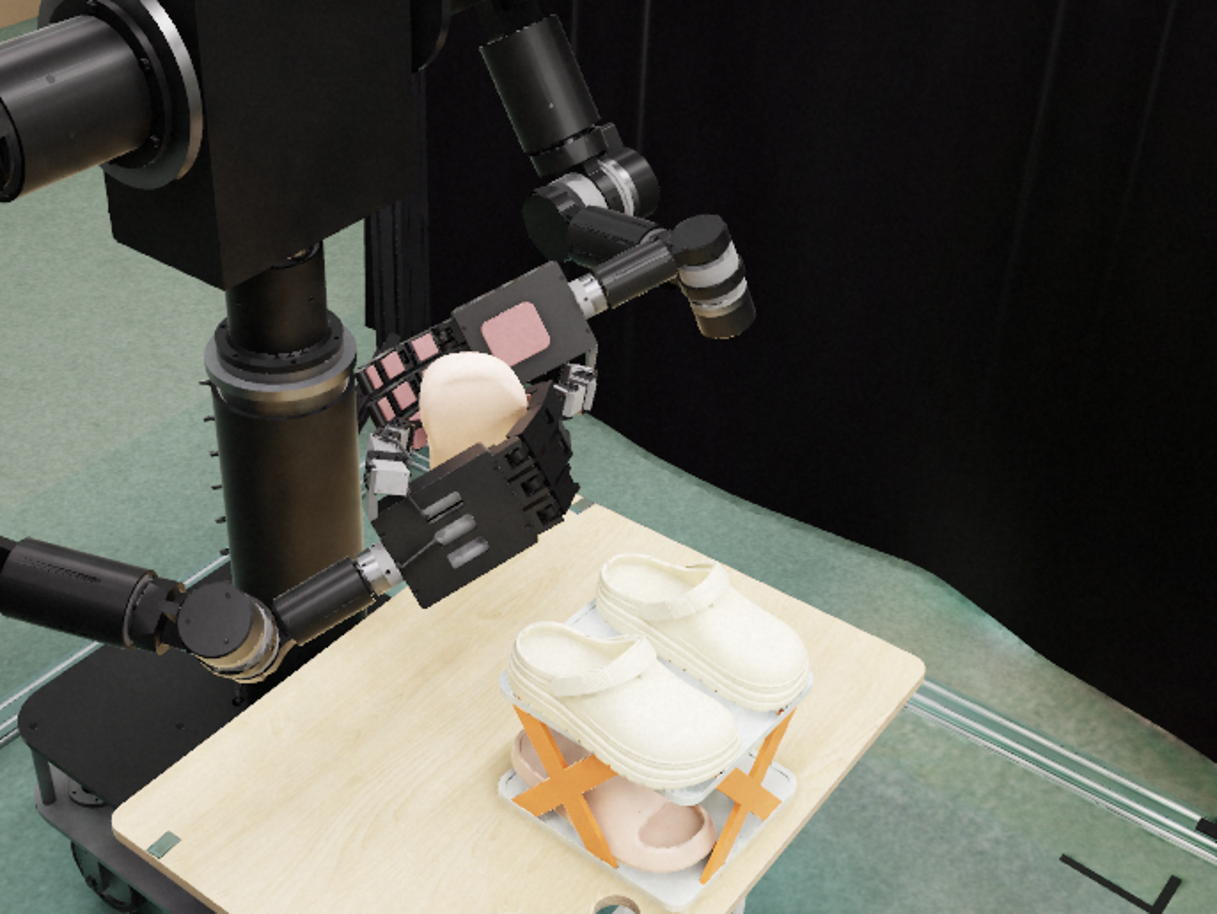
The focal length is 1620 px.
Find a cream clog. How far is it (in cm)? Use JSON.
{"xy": [646, 703], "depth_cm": 159.9}
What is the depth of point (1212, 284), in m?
2.464
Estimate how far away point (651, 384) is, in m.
3.313
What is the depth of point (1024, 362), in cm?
274.7
